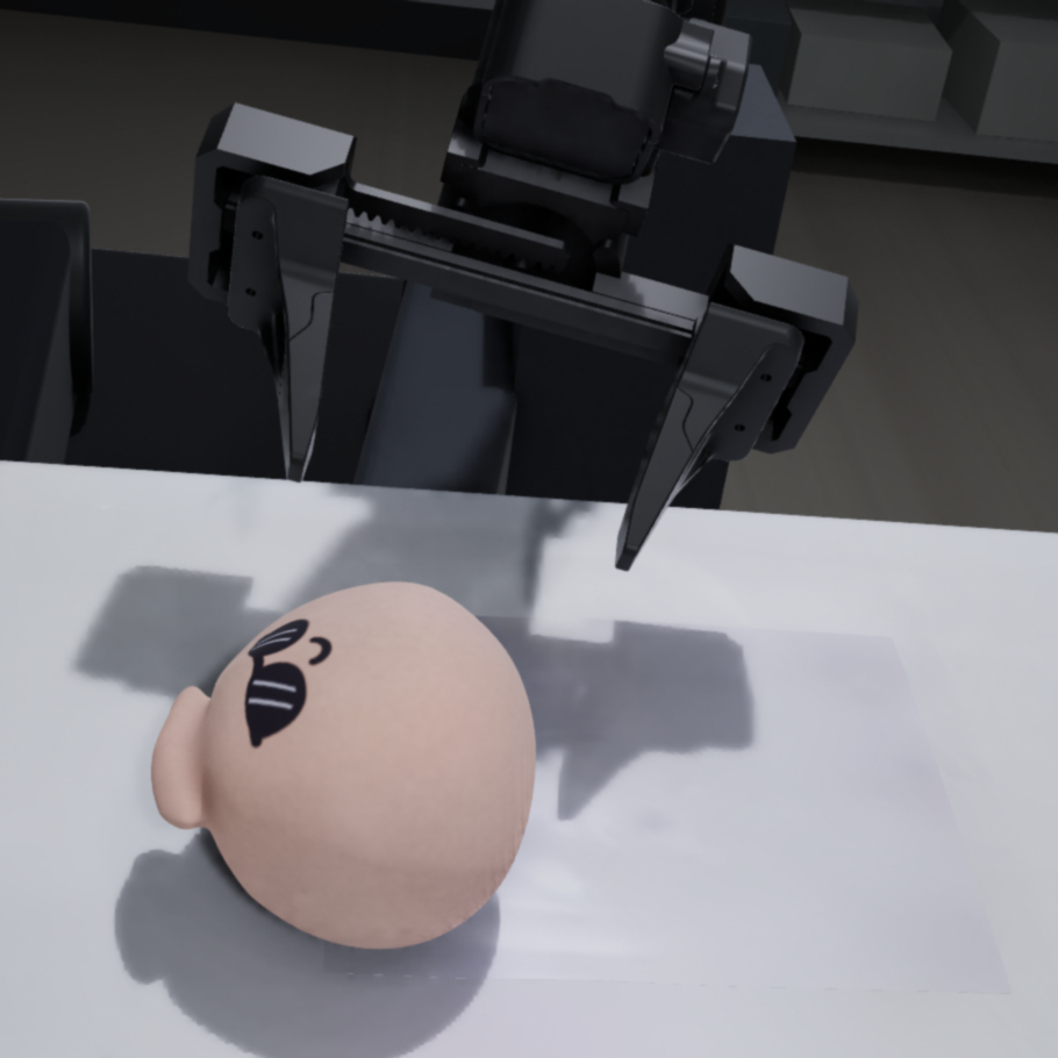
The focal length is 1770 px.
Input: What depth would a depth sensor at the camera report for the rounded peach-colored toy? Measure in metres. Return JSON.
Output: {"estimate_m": 0.391}
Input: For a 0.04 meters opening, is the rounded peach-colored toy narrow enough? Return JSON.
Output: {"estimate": false}
